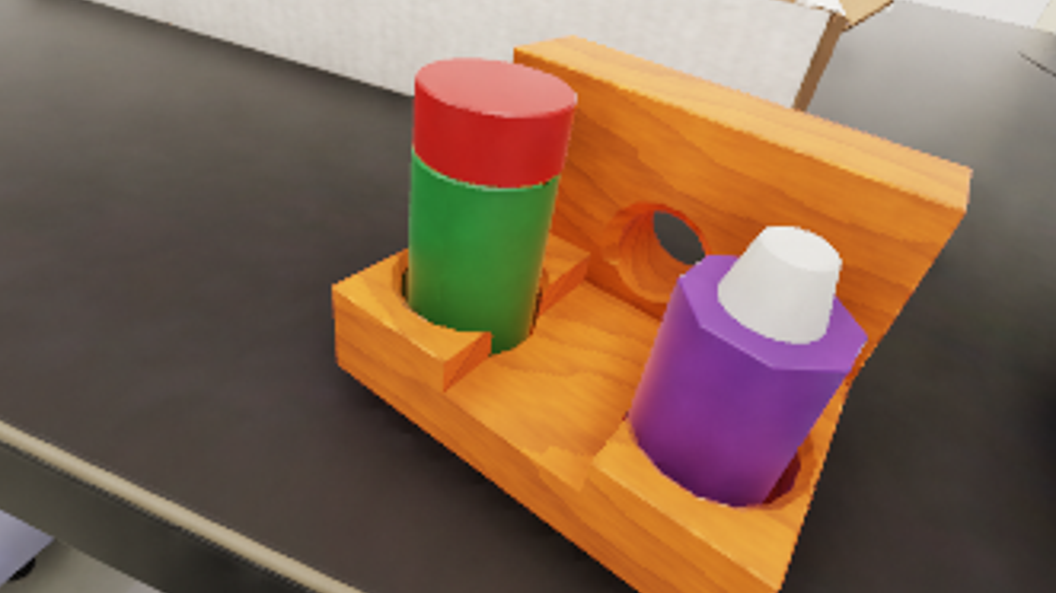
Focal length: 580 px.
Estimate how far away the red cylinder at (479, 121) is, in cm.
6.2
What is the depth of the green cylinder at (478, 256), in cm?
7.2
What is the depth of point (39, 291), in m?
0.090
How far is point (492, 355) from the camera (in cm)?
7.7
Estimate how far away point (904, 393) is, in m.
0.103
